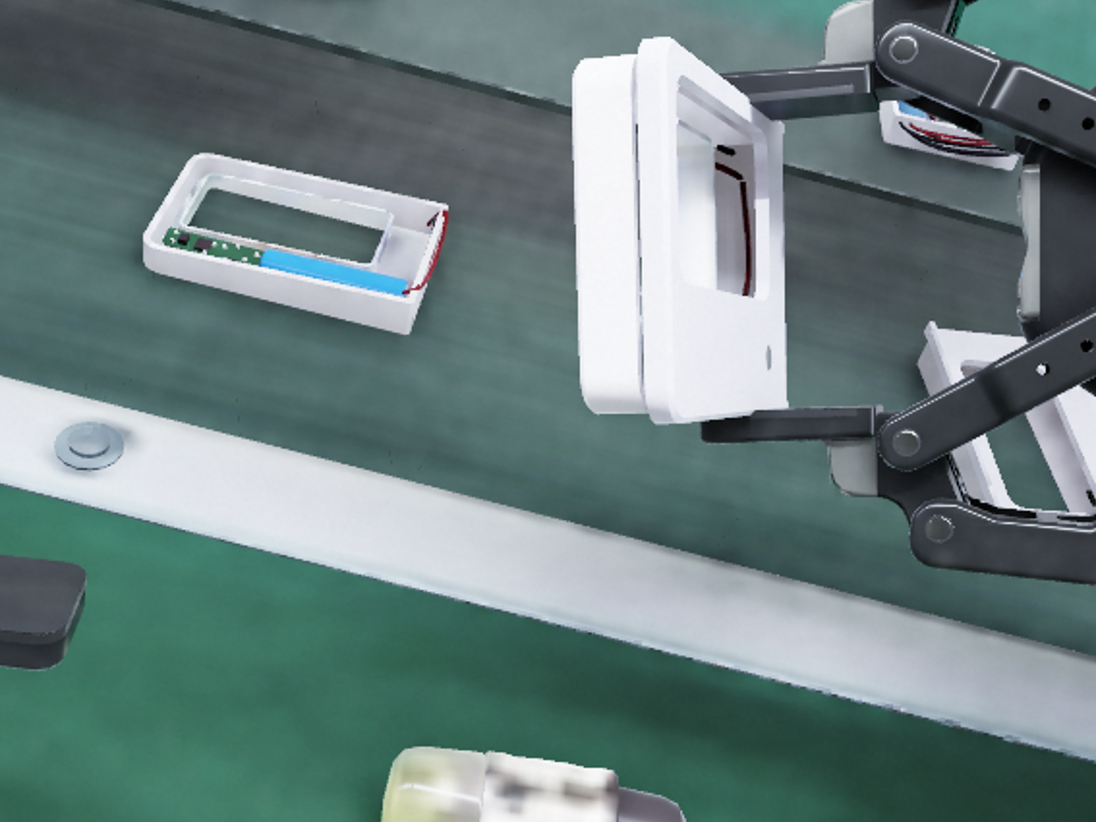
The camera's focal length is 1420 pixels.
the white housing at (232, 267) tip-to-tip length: 10.0 cm
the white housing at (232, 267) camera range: 48.8 cm
